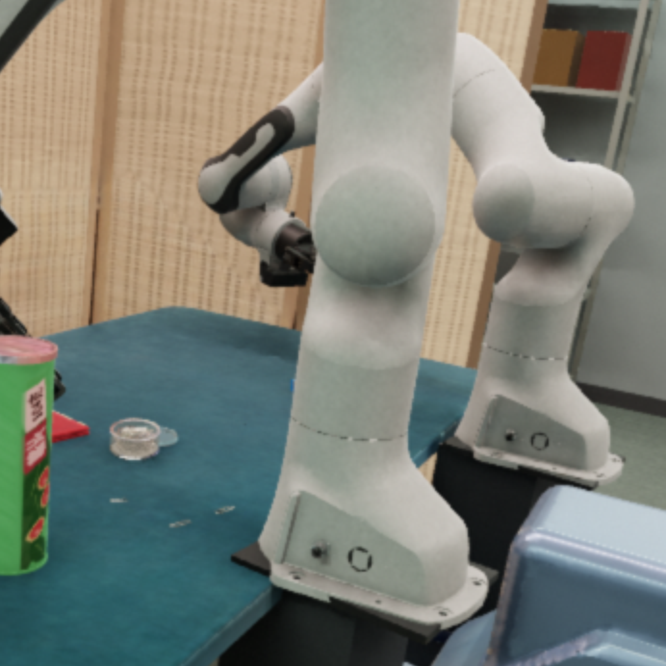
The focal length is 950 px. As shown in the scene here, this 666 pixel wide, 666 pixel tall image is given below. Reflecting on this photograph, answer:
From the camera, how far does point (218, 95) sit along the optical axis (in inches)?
80.72

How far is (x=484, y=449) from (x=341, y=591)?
0.505 meters

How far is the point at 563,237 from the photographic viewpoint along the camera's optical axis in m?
1.256

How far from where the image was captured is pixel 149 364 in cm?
152.7

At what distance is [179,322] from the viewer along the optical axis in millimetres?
1858

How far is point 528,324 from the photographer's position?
127.7 cm

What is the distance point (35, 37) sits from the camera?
182.1 centimetres

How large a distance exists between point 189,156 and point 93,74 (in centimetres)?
26.3

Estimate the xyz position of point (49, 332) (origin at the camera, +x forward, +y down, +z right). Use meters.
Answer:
(2.031, -0.003, -0.617)

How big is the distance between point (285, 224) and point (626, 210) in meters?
0.631

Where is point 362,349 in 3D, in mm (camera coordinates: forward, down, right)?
(841, 15, 25)

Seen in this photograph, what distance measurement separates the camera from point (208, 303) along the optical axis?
214.0 centimetres

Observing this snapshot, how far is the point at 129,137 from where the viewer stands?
2.087 metres

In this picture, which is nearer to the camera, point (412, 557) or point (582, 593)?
point (412, 557)

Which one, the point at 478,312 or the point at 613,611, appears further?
the point at 478,312

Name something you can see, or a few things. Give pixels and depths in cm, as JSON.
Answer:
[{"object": "green chips can", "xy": [24, 497], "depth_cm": 78.5}]

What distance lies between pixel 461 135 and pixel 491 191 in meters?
0.161

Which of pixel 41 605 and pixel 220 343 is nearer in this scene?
pixel 41 605
